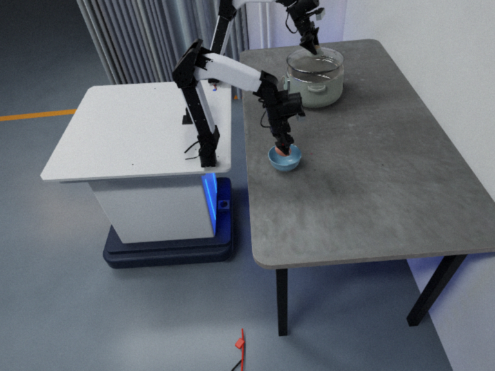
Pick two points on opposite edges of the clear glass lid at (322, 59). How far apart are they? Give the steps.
Real span ≈ 23.9 cm
Endpoints: (286, 59), (344, 59)
Apparent span = 344 − 286 = 58 px
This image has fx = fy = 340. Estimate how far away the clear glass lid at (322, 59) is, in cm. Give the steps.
Distance = focal length × real span / apparent span = 340 × 23.9 / 58 = 140.1 cm
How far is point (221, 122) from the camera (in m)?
1.472
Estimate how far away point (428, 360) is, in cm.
145.5
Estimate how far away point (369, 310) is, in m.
1.622
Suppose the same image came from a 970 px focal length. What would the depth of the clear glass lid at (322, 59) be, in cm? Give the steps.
Distance = focal length × real span / apparent span = 970 × 23.9 / 58 = 399.7 cm
